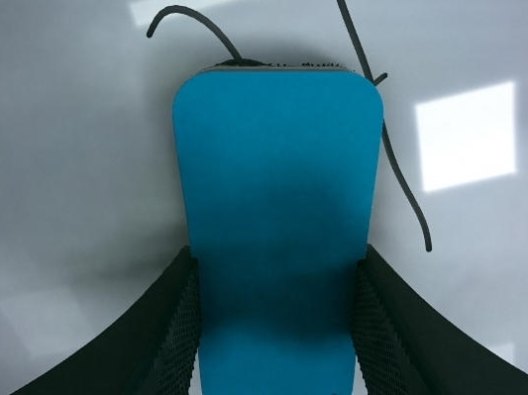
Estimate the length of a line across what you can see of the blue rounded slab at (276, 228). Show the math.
True span ≈ 4.7 cm
Edge pixels: (188, 228), (368, 228)
Apparent span = 368 - 188 = 180 px
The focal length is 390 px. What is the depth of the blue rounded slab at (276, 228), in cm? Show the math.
Depth = focal length * true span / apparent span = 390 * 4.7 / 180 = 10.2 cm
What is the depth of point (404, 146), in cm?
11.7
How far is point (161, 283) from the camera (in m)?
0.093
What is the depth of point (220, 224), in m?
0.100
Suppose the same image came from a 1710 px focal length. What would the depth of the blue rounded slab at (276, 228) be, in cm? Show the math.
Depth = focal length * true span / apparent span = 1710 * 4.7 / 180 = 44.6 cm
